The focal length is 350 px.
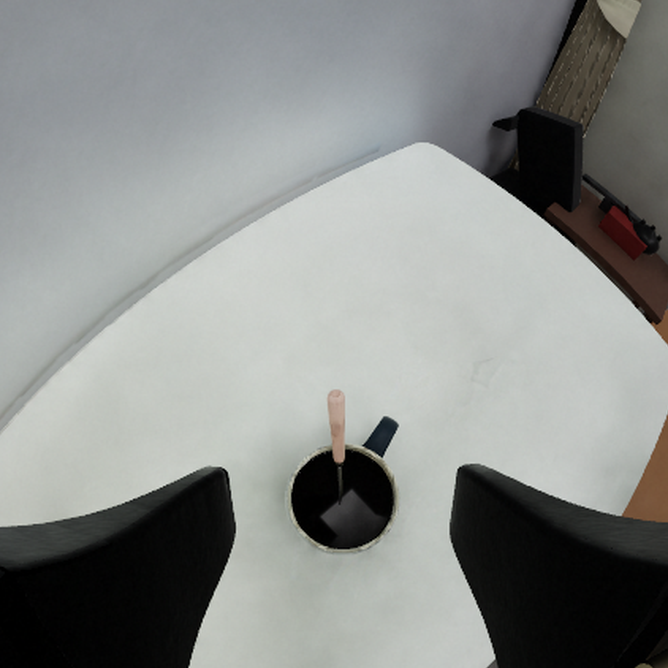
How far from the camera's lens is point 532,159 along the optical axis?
77.0 centimetres

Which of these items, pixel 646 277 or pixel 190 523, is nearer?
pixel 190 523

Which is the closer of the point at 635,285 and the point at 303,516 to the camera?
the point at 303,516

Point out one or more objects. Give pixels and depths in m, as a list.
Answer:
- spoon [337, 428]: 0.216 m
- red box [633, 250]: 0.695 m
- dark blue mug [325, 521]: 0.245 m

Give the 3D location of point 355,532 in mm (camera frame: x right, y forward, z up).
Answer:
(16, 241, -151)

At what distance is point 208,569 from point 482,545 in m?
0.06

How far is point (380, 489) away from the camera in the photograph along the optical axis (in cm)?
25.8

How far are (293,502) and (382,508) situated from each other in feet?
0.23

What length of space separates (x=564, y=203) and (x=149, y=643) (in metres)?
1.06

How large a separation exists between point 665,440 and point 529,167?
131.7cm

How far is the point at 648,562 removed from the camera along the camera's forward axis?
0.02m

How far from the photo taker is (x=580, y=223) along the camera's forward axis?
75.7 cm

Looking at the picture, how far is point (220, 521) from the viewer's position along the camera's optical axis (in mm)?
73

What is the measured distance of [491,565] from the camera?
0.06m

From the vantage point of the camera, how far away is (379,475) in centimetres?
26.3

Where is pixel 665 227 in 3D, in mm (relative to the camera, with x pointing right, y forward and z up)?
(966, 693, 359)

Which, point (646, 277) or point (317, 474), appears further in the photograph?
point (646, 277)

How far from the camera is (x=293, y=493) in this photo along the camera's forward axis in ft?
0.84
